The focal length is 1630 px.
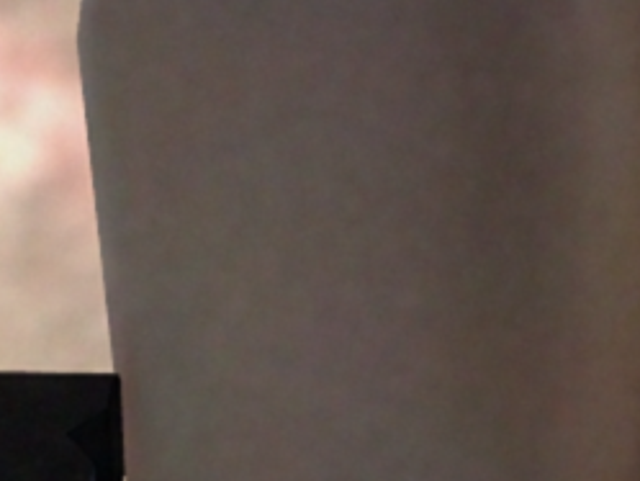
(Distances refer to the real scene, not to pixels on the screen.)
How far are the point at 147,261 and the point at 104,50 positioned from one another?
0.034 ft

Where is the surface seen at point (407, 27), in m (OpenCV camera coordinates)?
(0.004, -0.009, 0.070)

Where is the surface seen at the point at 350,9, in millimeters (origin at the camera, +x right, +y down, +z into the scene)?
(1, -10, 70)

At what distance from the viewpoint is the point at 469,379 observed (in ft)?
0.229

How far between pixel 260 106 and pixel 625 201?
1.7cm

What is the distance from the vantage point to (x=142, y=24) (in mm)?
75

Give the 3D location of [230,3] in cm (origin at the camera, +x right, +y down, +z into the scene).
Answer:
(-0.4, -1.0, 7.2)

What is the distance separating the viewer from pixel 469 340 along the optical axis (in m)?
0.070

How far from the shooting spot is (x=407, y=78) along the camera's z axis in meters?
0.070

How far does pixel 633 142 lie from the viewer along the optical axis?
0.074 m

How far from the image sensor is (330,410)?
0.230 ft

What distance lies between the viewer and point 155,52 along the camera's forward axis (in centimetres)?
7.5

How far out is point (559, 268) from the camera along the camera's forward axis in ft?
0.234

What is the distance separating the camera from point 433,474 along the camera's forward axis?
2.75 inches
